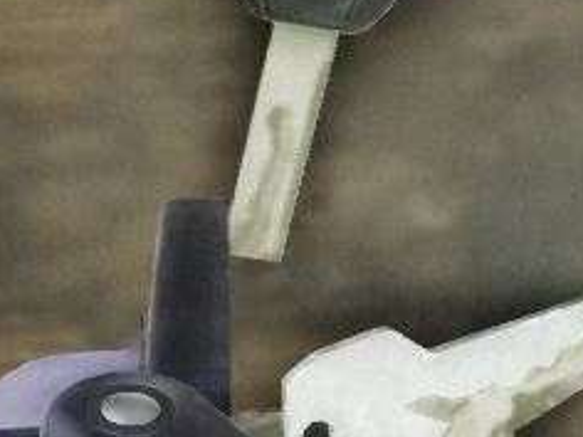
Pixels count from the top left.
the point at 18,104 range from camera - 0.240 m
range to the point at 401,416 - 0.248 m
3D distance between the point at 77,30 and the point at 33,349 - 0.056 m
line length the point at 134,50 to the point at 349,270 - 0.049 m
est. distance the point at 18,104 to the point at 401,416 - 0.072 m
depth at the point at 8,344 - 0.262 m
